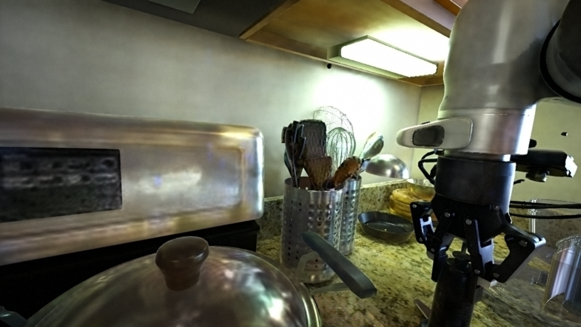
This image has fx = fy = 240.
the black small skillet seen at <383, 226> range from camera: 0.722 m
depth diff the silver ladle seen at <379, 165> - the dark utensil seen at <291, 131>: 0.126 m
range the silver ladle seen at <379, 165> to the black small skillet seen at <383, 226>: 0.326 m
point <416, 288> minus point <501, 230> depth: 0.192 m
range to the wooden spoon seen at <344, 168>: 0.490 m
